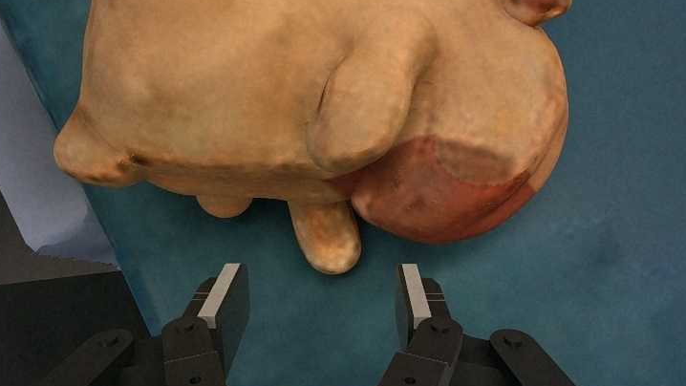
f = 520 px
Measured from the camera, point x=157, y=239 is 28.4 centimeters away.
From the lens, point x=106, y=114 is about 17.5 centimeters away.
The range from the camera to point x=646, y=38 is 29.3 centimeters.
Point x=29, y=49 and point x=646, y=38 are 34.6 centimeters apart.
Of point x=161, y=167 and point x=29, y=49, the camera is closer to point x=161, y=167.
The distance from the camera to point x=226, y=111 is 17.3 centimeters.
